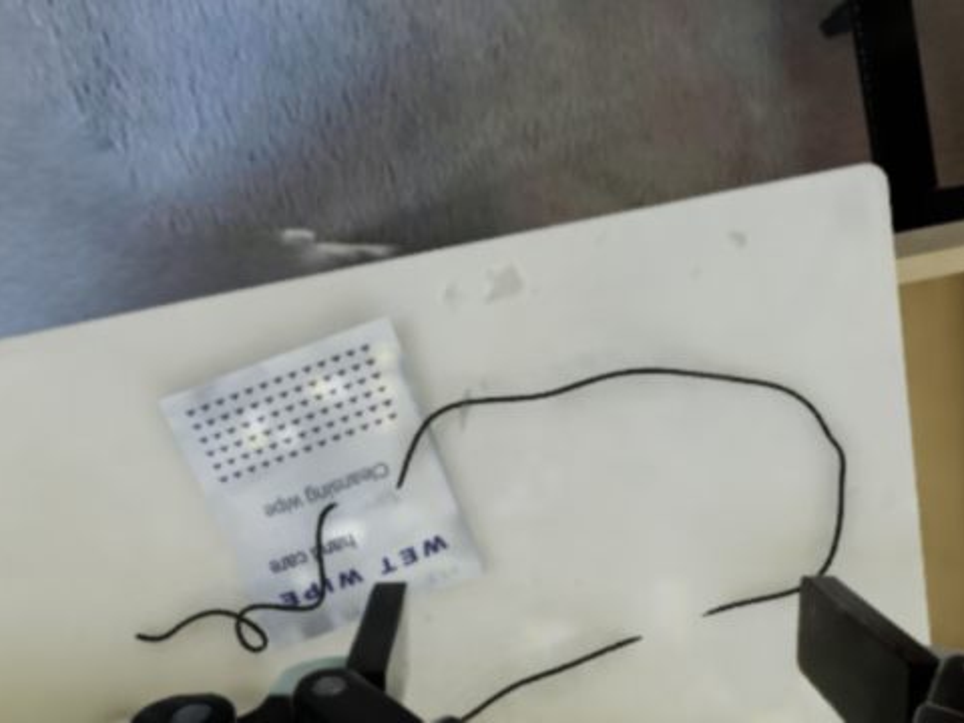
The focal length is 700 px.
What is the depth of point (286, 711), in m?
0.108
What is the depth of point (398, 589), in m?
0.144
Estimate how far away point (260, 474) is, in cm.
19.5
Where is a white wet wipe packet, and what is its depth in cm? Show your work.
Pixel: (262, 454)
Endpoints: (219, 526), (436, 442)
Apparent size = √((436 - 219)² + (526 - 442)²) = 233 px
Physical size ≈ 6.5 cm
Depth = focal length · physical size / apparent size = 700 · 6.5 / 233 = 19.5 cm
